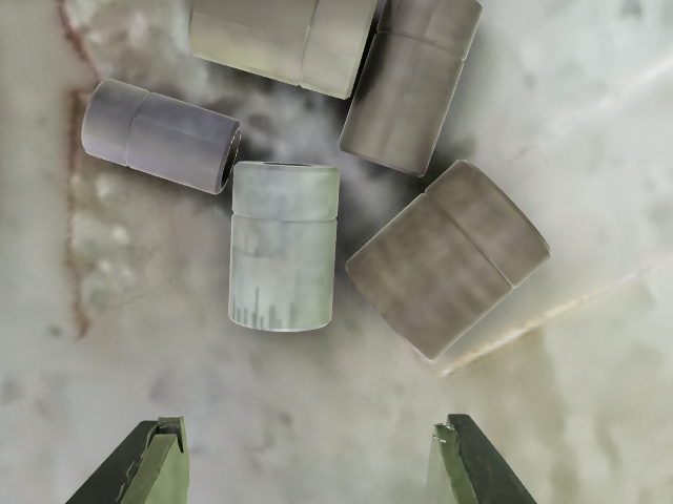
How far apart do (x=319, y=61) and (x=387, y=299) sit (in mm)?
54

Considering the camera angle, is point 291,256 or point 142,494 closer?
point 142,494

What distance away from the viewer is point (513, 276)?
0.170 m

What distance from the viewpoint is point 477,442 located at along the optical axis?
86 mm

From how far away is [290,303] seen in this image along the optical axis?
0.174m

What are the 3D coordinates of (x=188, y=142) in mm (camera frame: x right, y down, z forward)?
(-34, -25, 174)

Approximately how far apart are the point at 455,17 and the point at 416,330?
0.070m

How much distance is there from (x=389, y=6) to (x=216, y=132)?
0.161 ft

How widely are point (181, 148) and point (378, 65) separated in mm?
49

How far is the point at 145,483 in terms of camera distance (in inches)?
3.08

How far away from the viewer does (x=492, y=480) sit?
0.077m

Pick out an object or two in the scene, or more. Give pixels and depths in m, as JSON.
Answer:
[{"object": "grey socket", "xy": [276, 294], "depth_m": 0.173}]

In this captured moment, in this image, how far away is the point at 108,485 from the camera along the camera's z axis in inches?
3.06

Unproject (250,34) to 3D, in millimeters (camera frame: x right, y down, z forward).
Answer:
(-18, -47, 163)

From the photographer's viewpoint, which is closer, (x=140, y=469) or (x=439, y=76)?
(x=140, y=469)

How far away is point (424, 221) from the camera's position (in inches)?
6.67

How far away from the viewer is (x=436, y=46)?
16.9cm
